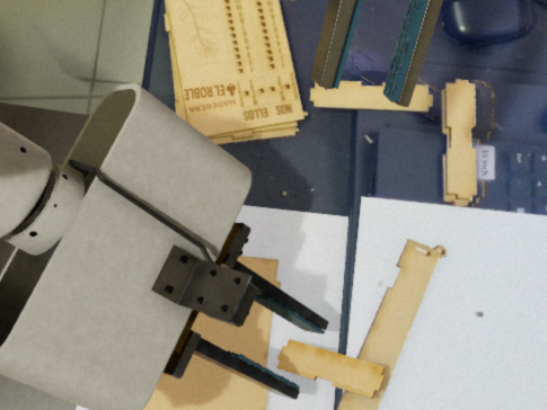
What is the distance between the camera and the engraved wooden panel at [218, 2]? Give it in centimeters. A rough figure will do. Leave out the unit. 72
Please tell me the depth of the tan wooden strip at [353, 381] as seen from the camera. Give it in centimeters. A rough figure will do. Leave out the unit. 60
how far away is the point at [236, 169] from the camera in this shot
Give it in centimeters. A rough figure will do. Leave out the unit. 55
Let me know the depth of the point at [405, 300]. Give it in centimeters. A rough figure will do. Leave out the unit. 62
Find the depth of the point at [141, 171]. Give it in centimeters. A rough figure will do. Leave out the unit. 51
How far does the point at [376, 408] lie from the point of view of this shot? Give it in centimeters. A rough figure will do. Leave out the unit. 60
